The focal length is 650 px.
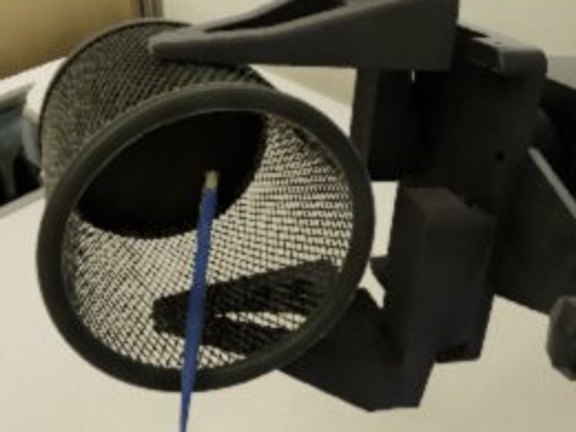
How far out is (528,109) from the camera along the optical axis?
17.8cm

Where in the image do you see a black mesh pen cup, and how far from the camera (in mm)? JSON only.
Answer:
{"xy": [171, 114], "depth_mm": 143}

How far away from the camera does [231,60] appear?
6.69 inches

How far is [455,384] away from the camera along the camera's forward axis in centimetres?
34.1

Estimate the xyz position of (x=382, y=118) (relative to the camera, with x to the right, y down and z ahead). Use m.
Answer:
(0.031, -0.033, 0.221)

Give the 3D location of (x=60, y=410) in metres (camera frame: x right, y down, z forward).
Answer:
(-0.112, 0.095, 0.320)

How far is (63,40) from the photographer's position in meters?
0.664

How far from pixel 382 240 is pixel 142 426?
191 millimetres

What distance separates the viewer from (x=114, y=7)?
0.693 metres

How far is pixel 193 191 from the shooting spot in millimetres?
259

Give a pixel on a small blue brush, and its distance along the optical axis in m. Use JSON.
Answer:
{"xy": [200, 282], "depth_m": 0.206}

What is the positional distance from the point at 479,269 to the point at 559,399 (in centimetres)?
17.5

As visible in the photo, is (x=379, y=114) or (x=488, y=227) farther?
(x=379, y=114)

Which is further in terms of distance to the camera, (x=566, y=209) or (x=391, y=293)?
(x=391, y=293)

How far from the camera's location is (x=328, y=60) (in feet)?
0.548

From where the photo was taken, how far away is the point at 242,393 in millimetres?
332

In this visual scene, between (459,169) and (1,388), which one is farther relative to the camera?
(1,388)

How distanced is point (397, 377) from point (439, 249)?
0.045m
